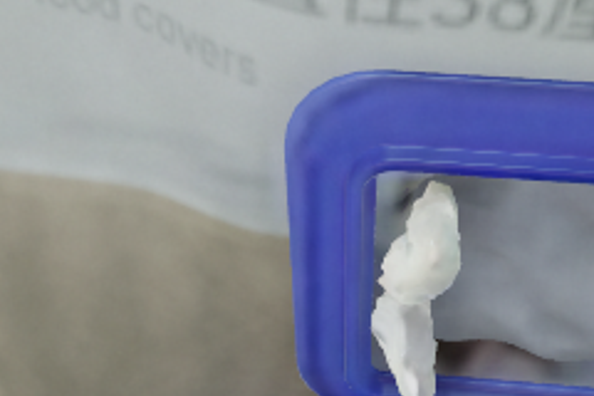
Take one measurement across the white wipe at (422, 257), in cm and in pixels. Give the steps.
True size ~ 2.6 cm
Edges: (397, 383), (437, 183)
Apparent size = sqrt((437 - 397)**2 + (383 - 183)**2) = 204 px
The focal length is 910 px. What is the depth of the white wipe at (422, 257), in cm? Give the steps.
Depth = focal length * true size / apparent size = 910 * 2.6 / 204 = 11.6 cm
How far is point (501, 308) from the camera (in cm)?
12.6
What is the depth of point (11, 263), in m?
0.127
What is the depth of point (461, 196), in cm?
11.2
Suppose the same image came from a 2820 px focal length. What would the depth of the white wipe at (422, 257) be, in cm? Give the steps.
Depth = focal length * true size / apparent size = 2820 * 2.6 / 204 = 35.9 cm
